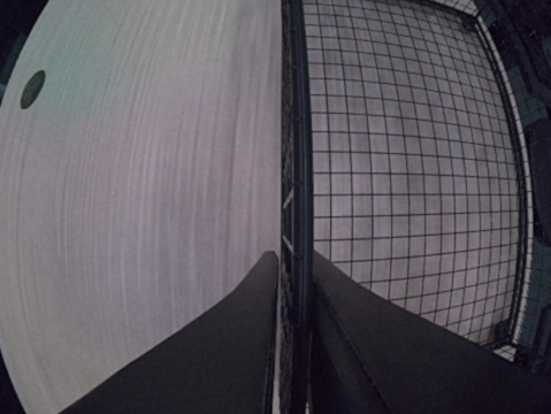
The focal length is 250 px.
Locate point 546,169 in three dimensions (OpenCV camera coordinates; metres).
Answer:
(0.633, -0.086, 0.328)

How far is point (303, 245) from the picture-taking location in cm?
4.4

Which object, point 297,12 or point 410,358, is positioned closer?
point 410,358

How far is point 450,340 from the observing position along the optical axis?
2.2 cm

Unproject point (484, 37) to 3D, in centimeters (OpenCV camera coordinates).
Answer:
(20.8, -16.8, 14.4)

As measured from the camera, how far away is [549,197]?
0.324 meters

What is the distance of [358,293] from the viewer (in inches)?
1.59

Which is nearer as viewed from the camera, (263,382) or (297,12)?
(263,382)

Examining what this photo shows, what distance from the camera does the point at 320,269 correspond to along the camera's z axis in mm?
54

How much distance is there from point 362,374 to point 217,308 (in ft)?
0.078

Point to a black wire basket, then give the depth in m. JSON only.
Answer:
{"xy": [300, 160], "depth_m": 0.045}

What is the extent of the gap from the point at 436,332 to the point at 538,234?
68.4 cm

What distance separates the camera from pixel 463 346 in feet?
0.068

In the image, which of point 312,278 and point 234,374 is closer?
point 234,374

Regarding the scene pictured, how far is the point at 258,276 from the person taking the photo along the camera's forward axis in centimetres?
5.3

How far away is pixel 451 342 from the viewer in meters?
0.022
